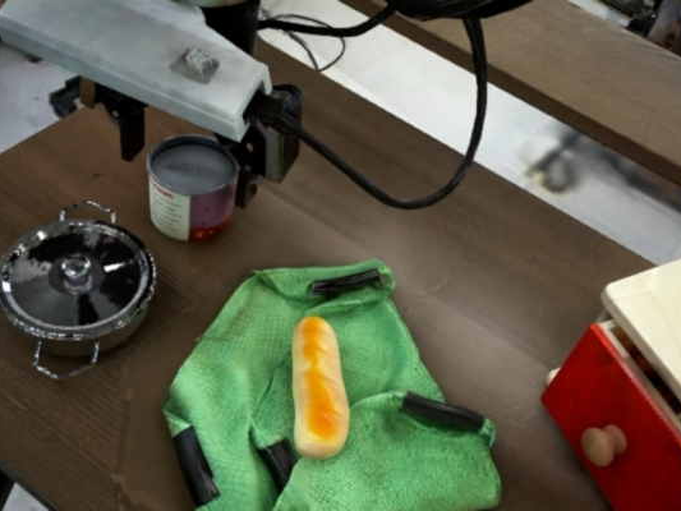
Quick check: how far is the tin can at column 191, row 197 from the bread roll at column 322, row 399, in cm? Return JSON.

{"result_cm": 17.7}

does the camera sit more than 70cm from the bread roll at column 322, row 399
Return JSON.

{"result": false}

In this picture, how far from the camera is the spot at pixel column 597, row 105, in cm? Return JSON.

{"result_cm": 56.6}

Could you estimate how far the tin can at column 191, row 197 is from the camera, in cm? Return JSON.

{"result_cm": 54.6}

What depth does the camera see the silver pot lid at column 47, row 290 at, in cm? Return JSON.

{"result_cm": 49.4}

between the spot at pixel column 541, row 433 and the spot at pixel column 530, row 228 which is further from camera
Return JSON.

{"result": "spot at pixel column 530, row 228"}

